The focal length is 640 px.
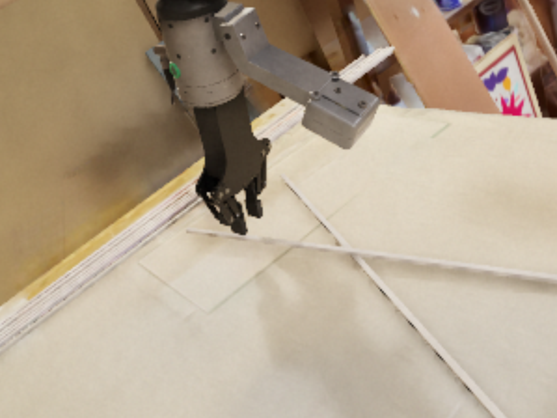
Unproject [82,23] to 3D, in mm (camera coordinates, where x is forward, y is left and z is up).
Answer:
(1423, 445, 422)

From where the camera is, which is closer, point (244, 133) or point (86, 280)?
point (244, 133)

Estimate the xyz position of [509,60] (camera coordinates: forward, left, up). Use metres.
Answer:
(1.985, -0.672, 0.435)

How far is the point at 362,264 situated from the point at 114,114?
1043mm

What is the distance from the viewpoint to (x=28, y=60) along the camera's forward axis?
1.37 meters

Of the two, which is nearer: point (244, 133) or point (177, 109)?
point (244, 133)

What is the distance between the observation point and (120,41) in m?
1.46

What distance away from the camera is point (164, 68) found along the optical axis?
55.6 cm

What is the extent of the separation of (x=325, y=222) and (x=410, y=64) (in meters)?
0.92

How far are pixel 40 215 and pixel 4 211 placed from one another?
7.6cm

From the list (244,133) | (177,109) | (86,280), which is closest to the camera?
(244,133)

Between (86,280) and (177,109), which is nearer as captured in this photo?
(86,280)

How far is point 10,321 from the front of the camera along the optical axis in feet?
2.29

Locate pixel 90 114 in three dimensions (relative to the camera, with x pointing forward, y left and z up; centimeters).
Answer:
(143.3, 43.1, 21.6)

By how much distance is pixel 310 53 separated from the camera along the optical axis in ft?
5.67

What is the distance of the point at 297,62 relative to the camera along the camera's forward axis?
494mm

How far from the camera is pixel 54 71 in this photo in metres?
1.40

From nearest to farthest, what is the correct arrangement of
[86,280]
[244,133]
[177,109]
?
[244,133] < [86,280] < [177,109]

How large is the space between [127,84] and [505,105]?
1.14m

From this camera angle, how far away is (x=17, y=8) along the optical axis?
1.36 meters

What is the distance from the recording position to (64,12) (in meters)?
1.40

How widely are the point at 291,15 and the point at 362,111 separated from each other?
4.243ft

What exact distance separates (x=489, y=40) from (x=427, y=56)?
0.61 meters
